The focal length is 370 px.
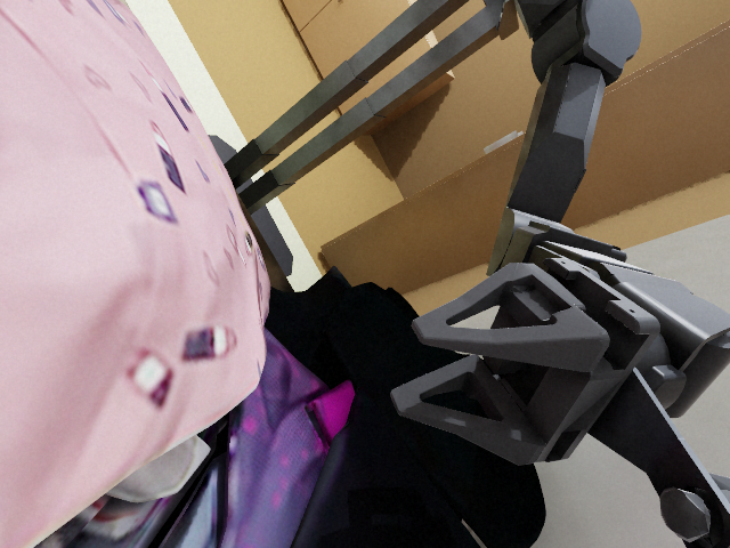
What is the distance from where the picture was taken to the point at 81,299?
9.6 cm

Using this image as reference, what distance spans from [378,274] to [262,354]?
1.736 metres

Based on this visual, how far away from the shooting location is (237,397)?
148mm

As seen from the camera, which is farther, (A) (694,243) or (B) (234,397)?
(A) (694,243)

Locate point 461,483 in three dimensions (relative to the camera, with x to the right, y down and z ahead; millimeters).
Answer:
(86, 187, 327)

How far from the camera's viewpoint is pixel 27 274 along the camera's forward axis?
0.088 meters

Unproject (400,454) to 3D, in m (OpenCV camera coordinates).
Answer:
(0.026, 0.129, 0.262)

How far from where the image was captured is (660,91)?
4.073 feet

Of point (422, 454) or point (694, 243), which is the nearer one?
point (422, 454)

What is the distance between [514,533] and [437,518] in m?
0.150

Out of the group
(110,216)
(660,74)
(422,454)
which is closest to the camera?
(110,216)

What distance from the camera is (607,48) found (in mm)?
538

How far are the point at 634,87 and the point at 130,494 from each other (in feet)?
5.522

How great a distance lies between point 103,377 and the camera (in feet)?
0.314

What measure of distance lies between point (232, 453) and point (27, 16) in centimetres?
19.8

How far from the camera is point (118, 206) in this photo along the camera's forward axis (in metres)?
0.116

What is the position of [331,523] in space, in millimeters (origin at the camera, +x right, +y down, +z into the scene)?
(-16, 122, 180)

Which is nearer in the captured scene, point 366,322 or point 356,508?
point 356,508

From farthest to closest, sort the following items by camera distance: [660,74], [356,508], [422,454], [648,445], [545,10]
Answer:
[660,74] → [545,10] → [422,454] → [356,508] → [648,445]

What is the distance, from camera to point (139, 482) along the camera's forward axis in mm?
168

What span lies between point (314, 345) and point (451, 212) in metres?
1.409

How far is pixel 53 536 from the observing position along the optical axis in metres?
0.146

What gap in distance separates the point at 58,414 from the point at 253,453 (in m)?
0.131
